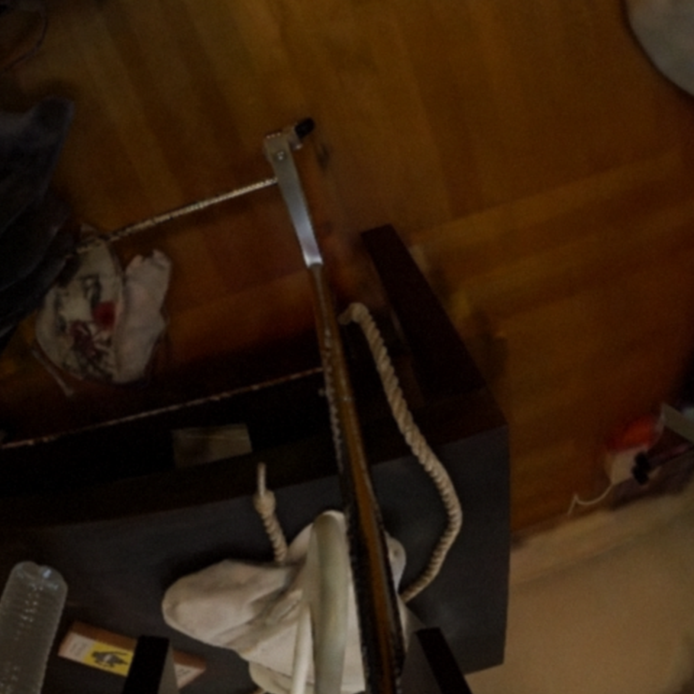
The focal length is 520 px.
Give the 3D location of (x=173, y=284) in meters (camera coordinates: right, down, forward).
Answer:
(-0.270, -0.096, 0.778)

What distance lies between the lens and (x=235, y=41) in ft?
1.960

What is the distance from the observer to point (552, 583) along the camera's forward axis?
1.142 meters

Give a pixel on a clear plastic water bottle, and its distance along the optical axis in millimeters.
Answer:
(36, 612), 394 millimeters

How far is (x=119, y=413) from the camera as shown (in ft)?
2.961

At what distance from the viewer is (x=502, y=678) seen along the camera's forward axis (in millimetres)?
986

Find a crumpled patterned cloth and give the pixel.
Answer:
[90,306]

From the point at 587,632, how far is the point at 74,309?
1.250 metres

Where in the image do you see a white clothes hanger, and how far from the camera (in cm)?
(325, 639), 11.0 cm

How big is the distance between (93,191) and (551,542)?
1261mm

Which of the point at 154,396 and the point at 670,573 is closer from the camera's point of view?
the point at 154,396

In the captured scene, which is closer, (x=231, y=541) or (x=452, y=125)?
(x=231, y=541)

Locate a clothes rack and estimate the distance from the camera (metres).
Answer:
[377, 593], 0.284 metres

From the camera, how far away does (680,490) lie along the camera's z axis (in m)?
1.170

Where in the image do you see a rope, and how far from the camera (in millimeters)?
(362, 319), 460 millimeters

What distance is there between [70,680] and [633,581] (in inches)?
47.21

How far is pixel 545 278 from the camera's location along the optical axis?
0.866m

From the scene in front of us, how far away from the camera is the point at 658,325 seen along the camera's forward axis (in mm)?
967

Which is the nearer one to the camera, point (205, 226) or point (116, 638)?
point (116, 638)

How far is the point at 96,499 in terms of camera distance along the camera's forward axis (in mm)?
432

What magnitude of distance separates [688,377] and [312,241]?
0.976 metres

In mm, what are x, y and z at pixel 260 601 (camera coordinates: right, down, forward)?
(-71, 231, 430)
